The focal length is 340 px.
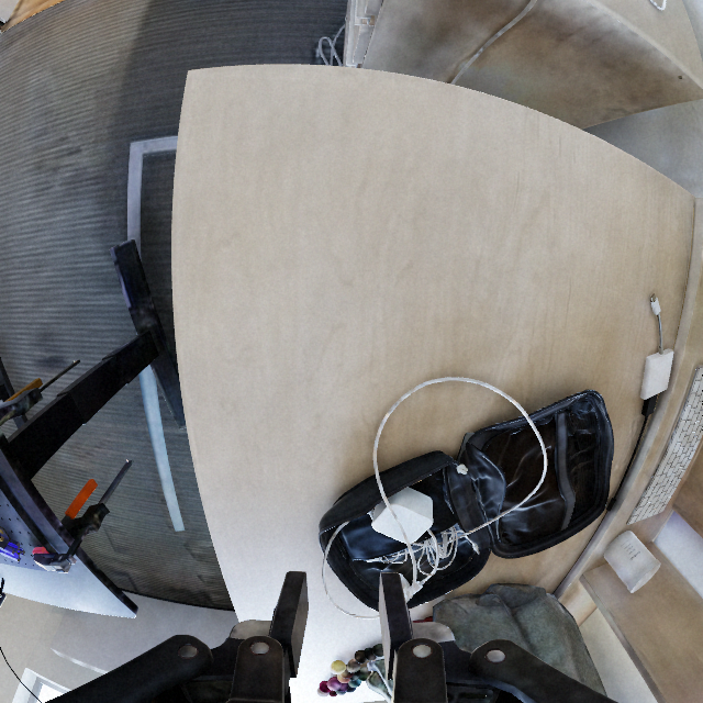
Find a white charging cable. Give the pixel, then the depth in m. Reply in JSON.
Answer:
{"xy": [419, 584], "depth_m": 0.323}

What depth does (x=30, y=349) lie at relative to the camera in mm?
911

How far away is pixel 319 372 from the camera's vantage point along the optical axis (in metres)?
0.263

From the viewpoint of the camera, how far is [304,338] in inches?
9.95

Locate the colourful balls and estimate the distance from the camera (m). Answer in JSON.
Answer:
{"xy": [335, 687], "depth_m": 0.455}

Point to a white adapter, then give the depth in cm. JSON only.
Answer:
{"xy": [658, 376], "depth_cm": 30.0}

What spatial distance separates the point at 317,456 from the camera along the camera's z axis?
287 millimetres

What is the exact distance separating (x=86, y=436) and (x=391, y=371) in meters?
1.370

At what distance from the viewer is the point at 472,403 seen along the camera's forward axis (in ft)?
0.942

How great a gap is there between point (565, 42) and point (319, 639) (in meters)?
0.994

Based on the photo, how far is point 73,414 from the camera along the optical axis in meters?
0.496

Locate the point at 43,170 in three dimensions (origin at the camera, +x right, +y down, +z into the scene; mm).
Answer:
(-1059, -621, 723)

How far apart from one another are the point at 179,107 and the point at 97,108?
32.3 cm

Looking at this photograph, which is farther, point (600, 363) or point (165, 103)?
point (165, 103)

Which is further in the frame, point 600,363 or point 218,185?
point 600,363

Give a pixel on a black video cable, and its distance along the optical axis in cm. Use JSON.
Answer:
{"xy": [649, 403], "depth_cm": 31.2}

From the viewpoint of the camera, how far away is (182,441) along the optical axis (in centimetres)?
109.1

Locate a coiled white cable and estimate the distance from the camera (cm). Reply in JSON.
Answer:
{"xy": [444, 551], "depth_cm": 30.5}

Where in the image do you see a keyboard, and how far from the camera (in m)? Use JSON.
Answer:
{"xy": [693, 416], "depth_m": 0.320}

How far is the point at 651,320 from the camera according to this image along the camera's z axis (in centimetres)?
28.6

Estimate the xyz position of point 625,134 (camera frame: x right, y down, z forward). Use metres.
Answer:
(0.690, -0.546, 0.545)

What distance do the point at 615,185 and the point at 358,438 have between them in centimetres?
34.4

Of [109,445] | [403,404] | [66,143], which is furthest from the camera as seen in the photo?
[109,445]
